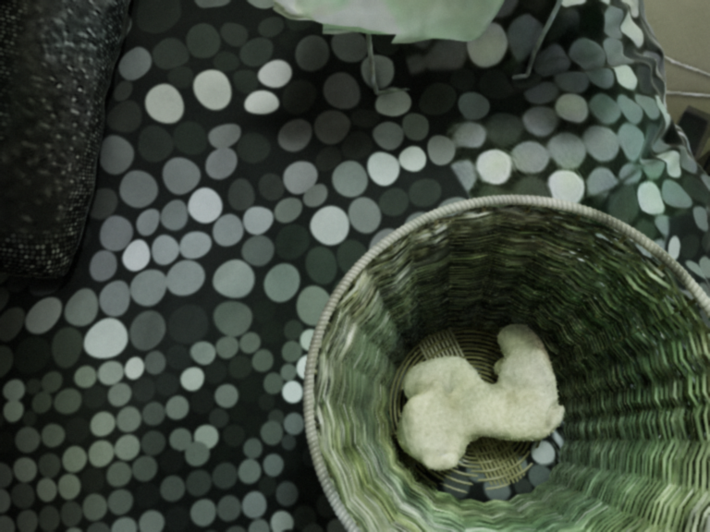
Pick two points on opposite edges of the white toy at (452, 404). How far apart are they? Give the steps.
Physical size ≈ 15.5 cm
Endpoints: (397, 422), (553, 373)
Size in the image = √((553 - 397)² + (422 - 373)²) = 164 px
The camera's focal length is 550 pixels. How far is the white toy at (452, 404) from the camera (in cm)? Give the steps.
Distance from the camera = focal length × physical size / size in the image = 550 × 15.5 / 164 = 52.0 cm
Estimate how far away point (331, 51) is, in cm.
70.7
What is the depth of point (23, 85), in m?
0.614
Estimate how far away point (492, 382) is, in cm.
60.2
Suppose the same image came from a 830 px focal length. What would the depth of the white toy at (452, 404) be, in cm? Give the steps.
Distance from the camera = focal length × physical size / size in the image = 830 × 15.5 / 164 = 78.4 cm
